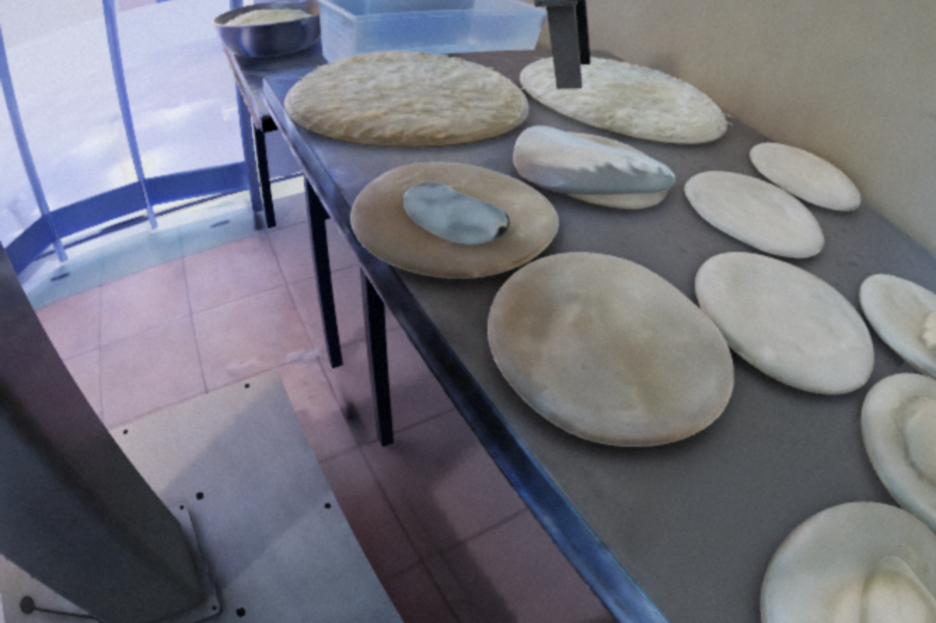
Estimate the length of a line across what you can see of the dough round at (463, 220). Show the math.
Real size ≈ 15.3 cm
Opposite edges: (350, 220), (559, 220)
Size in pixels = 559 − 350 = 209 px
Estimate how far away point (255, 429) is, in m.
0.727
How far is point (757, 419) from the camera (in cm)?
30.0
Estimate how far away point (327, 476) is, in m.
1.035
